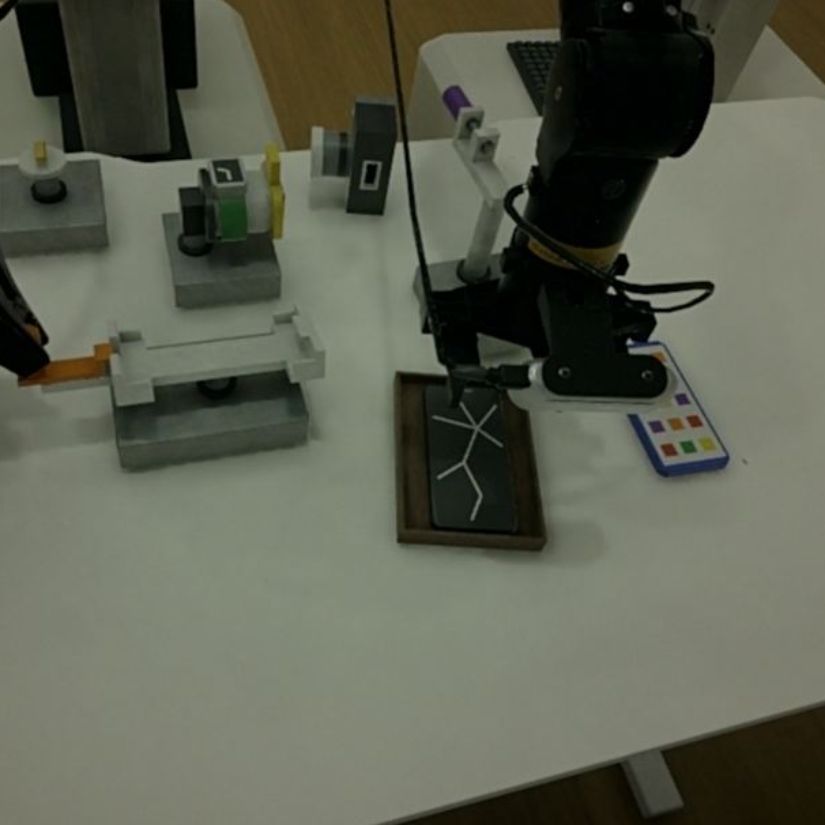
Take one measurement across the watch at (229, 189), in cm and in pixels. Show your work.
Real size ≈ 6.1 cm
Edges: (224, 156), (237, 239)
Size in pixels = sqrt((237 - 224)^2 + (239 - 156)^2) = 84 px
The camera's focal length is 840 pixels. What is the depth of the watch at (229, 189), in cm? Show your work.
Distance = focal length * real size / size in pixels = 840 * 6.1 / 84 = 61.0 cm
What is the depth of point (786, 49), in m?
1.668
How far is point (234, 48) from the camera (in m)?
1.470
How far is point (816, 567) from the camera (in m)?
0.582
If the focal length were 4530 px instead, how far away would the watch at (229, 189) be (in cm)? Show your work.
Distance = focal length * real size / size in pixels = 4530 * 6.1 / 84 = 329.0 cm
